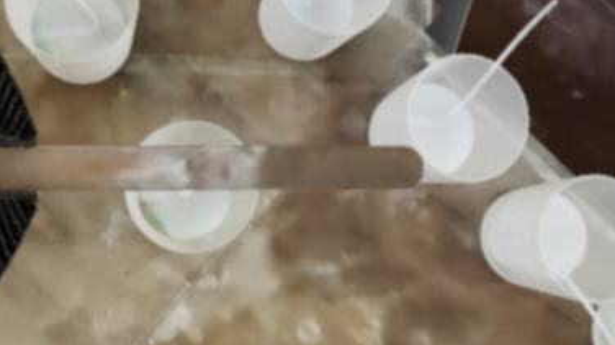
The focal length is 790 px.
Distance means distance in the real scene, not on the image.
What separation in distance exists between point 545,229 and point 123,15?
0.789 feet

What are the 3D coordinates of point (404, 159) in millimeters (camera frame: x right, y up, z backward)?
(25, 3, -204)

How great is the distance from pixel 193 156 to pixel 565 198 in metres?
0.278

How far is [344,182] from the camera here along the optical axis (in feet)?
0.659

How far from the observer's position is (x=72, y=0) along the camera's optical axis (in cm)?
37.5

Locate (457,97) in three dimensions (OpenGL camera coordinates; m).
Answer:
(0.076, 0.039, -0.409)

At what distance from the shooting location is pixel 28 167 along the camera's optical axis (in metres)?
0.187

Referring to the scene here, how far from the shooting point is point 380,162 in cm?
20.3

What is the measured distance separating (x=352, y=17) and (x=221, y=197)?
113 mm

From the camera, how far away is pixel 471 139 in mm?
409

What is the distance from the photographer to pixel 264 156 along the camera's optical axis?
7.77 inches

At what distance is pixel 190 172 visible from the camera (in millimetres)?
194

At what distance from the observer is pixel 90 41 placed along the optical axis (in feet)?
1.234

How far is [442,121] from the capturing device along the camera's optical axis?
398 millimetres

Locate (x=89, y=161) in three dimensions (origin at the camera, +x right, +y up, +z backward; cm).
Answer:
(-5.3, 0.3, -18.9)
